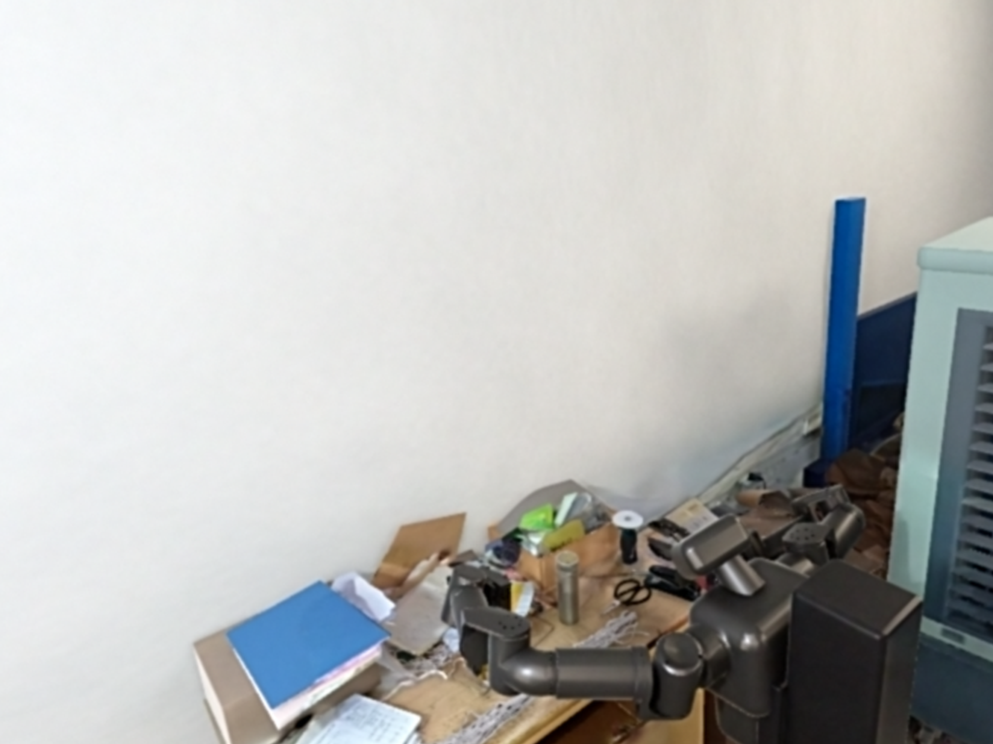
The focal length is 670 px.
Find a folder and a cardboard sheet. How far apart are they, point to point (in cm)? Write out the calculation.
Folder: at (325, 647), depth ≈ 149.8 cm
Cardboard sheet: at (420, 553), depth ≈ 193.7 cm
Difference in the image plane ≈ 15.5 cm
Depth difference = 193.7 - 149.8 = 43.9 cm
Straight-line distance = √(difference in the image plane² + depth difference²) = √(15.5² + 43.9²) = 46.6 cm
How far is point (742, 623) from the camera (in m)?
1.232
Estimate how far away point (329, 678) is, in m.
1.441
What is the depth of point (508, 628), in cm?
121.0
